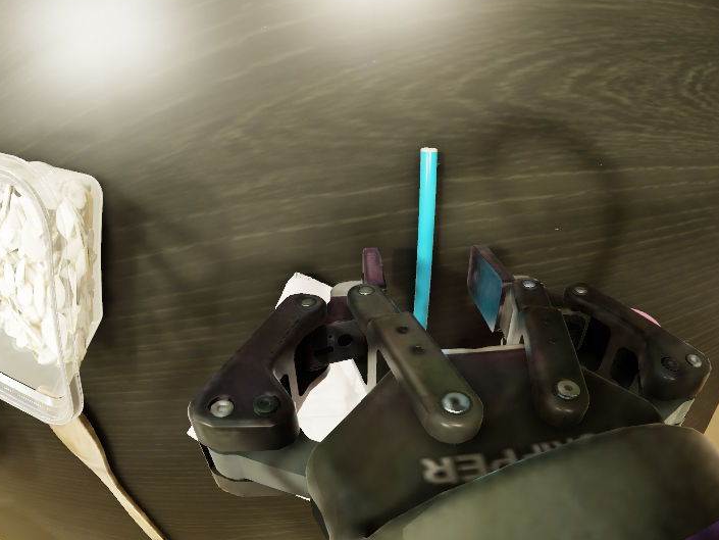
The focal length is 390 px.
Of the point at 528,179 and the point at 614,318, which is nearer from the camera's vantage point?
the point at 614,318

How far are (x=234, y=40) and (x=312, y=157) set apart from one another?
0.065 metres

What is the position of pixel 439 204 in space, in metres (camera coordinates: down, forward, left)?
(-0.031, 0.178, -0.037)

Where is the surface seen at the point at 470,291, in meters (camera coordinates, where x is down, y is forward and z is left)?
(0.010, 0.168, -0.049)

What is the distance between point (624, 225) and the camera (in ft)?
0.608

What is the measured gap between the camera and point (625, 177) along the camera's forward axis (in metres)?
0.174

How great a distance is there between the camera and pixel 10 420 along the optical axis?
238mm

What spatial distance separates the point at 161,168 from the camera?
6.46 inches

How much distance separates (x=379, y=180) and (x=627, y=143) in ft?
0.453

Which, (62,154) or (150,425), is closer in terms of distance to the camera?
(62,154)

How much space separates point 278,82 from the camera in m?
0.152

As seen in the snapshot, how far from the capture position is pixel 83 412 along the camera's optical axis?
229 mm

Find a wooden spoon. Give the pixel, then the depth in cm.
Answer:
(76,434), 23.0 cm

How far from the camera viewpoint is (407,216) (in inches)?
7.07

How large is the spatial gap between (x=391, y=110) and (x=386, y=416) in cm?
13.0

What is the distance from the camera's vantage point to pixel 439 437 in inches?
2.68

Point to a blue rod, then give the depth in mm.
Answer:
(425, 225), 173 mm

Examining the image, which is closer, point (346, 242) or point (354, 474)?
point (354, 474)

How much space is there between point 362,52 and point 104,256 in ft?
0.552
